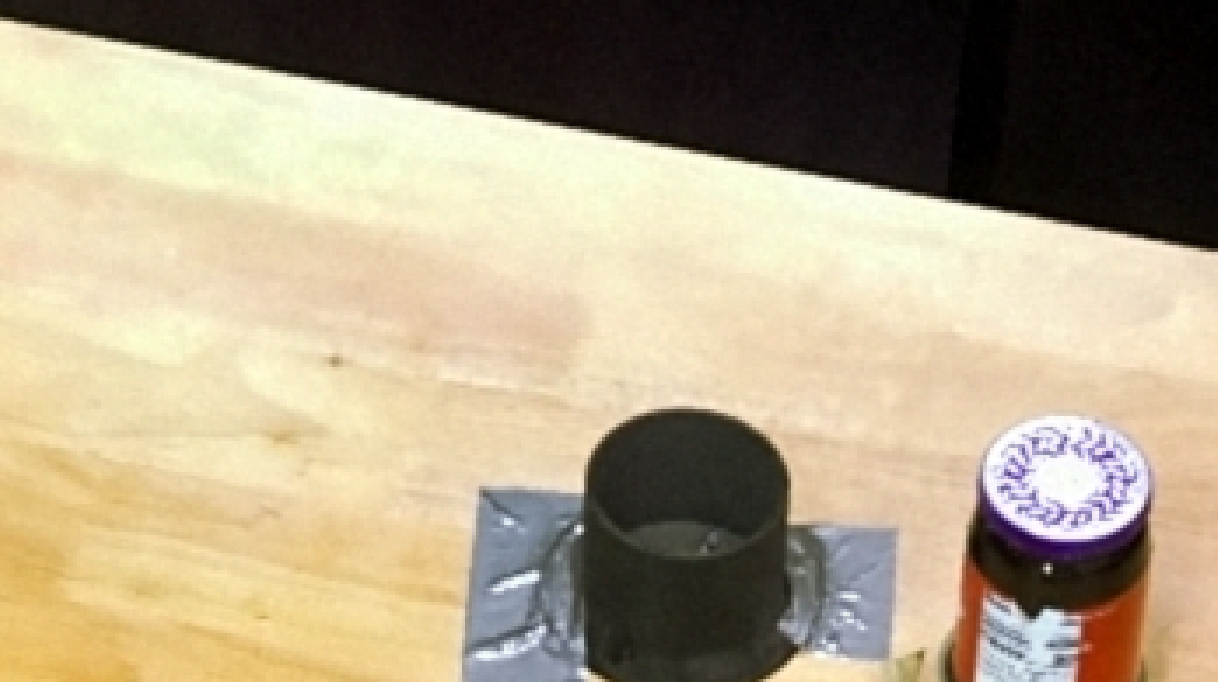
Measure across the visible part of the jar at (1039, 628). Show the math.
Actual size ≈ 7.2 cm
Edge pixels: (956, 619), (1143, 641)
Size in pixels = √((1143 − 956)² + (641 − 619)²) = 188 px
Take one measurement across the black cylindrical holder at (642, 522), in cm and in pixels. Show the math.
Actual size ≈ 8.0 cm
Edge pixels: (581, 558), (787, 547)
Size in pixels = √((787 − 581)² + (558 − 547)²) = 206 px
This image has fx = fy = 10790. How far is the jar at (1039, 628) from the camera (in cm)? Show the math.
Distance = focal length × actual size / size in pixels = 10790 × 7.2 / 188 = 413.2 cm
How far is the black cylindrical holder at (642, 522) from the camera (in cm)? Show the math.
Distance = focal length × actual size / size in pixels = 10790 × 8.0 / 206 = 419.0 cm
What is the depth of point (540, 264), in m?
4.332
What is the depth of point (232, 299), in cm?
432.2
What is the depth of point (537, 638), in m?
4.205
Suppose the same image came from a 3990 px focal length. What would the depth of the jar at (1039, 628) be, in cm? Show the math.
Distance = focal length × actual size / size in pixels = 3990 × 7.2 / 188 = 152.8 cm
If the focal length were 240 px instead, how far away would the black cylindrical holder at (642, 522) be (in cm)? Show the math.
Distance = focal length × actual size / size in pixels = 240 × 8.0 / 206 = 9.3 cm
